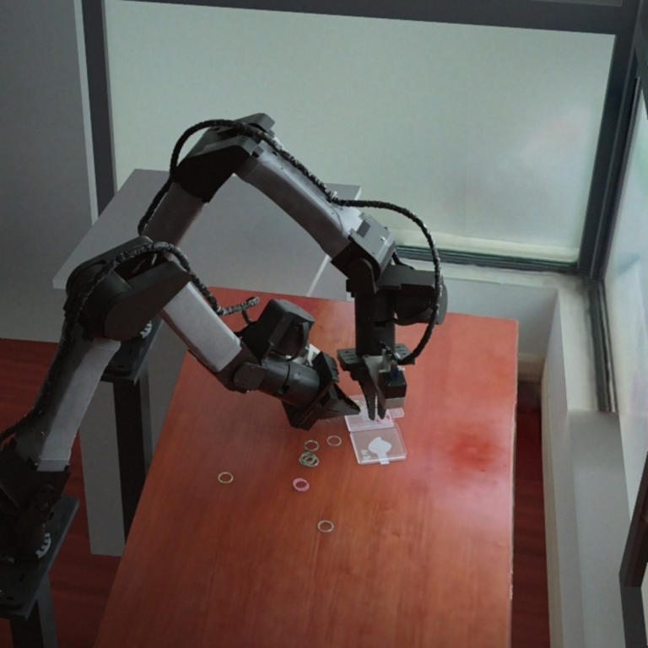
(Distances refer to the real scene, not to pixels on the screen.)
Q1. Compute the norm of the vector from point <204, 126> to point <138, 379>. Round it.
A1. 0.5m

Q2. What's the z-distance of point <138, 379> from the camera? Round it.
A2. 2.3m

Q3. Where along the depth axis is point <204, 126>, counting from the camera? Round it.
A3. 1.9m

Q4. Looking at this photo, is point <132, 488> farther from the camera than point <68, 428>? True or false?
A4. True

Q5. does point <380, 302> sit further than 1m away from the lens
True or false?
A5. True

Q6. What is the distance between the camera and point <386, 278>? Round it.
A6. 2.0m

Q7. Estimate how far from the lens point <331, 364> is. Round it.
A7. 2.0m

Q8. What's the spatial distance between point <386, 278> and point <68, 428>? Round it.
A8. 0.5m

